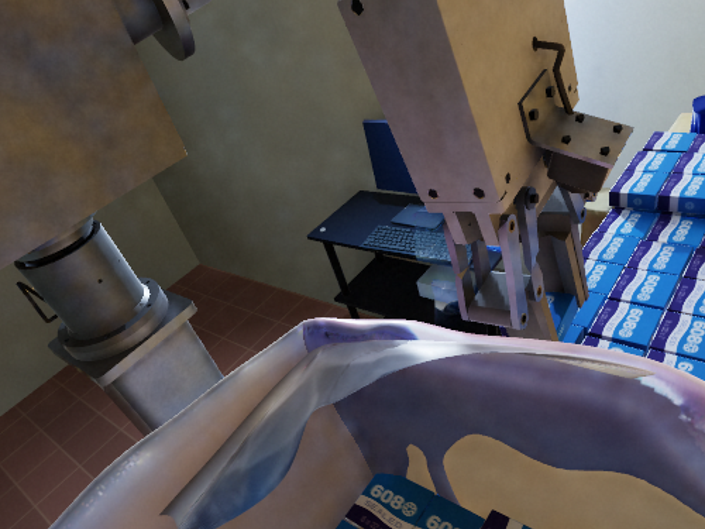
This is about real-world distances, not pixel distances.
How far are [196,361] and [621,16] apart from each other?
131.0 cm

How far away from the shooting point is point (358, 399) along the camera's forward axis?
0.23 metres

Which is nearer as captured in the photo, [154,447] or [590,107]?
[154,447]

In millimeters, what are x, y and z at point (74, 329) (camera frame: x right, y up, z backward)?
(-334, -82, -627)

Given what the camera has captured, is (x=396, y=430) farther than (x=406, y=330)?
Yes

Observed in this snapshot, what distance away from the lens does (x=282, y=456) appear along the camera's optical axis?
0.17 m

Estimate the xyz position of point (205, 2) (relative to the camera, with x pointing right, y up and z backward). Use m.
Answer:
(-0.172, 0.305, -0.652)

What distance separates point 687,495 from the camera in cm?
14.9

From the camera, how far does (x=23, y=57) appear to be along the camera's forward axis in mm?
497

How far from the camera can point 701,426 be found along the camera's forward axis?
125 millimetres

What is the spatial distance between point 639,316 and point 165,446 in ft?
0.96

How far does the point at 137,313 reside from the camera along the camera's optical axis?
0.64 m

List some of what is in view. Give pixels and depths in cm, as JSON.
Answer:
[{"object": "keyboard", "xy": [392, 240], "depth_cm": 184.7}]

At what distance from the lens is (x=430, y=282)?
6.752 feet

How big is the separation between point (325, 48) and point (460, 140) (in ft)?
6.31

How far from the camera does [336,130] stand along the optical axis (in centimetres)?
218.4

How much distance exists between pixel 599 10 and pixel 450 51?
142.4 centimetres

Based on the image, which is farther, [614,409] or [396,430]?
[396,430]
